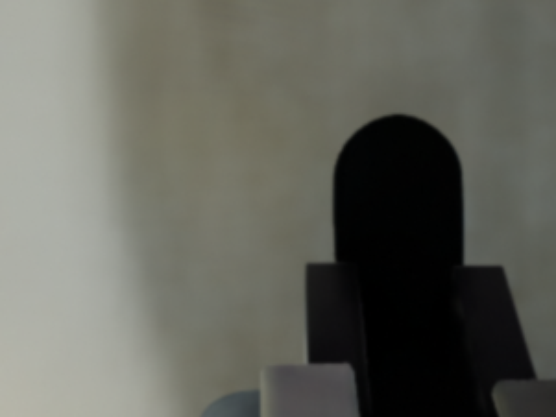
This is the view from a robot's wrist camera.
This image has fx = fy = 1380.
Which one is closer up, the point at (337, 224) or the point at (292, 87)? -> the point at (337, 224)
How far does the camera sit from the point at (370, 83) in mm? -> 262 mm
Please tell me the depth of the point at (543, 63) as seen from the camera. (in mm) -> 264 mm
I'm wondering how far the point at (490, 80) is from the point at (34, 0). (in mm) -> 90 mm
